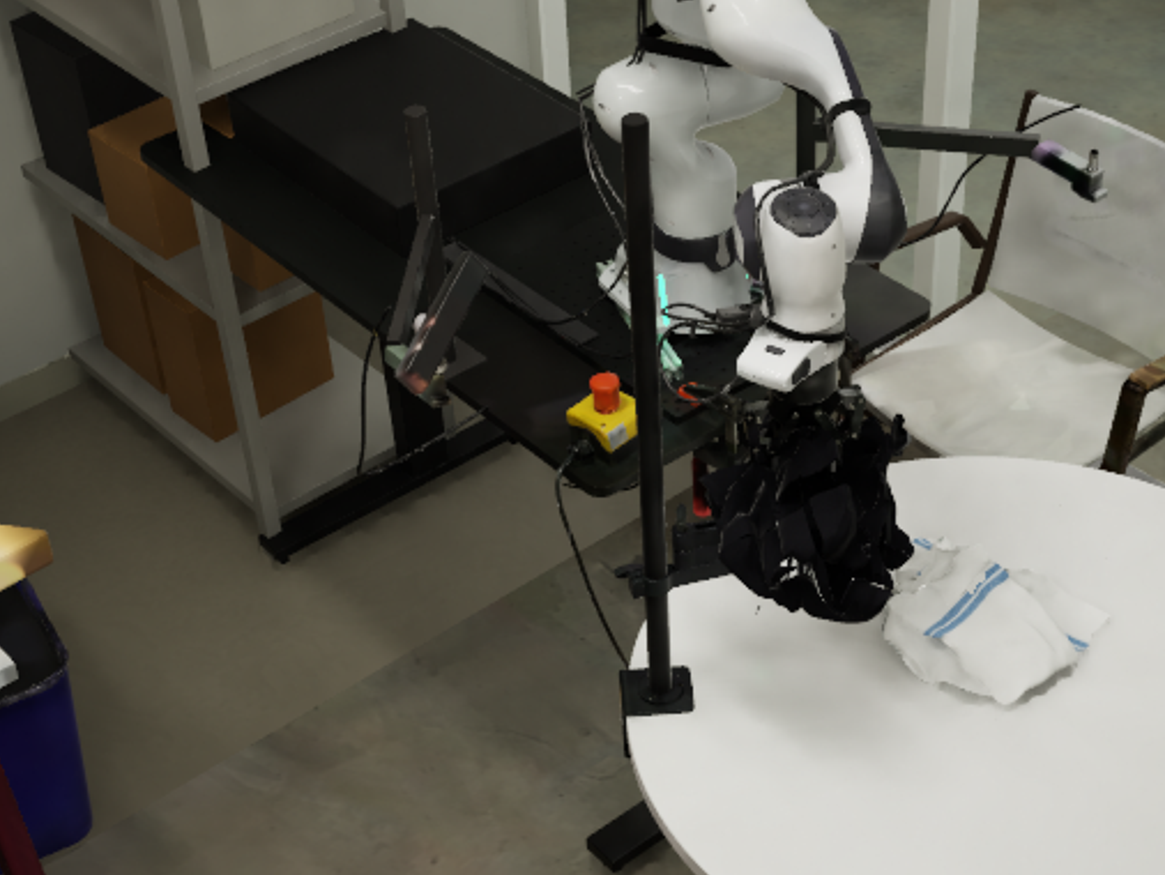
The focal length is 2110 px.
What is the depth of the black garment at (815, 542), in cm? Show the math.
Actual span ≈ 21.0 cm
Opposite edges: (800, 428), (826, 619)
Span in pixels = √((826 - 800)² + (619 - 428)²) = 193 px
Distance = focal length × actual span / span in pixels = 2110 × 21.0 / 193 = 229.6 cm
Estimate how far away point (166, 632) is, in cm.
369.0
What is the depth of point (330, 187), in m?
3.173
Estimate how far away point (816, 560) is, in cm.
224.6
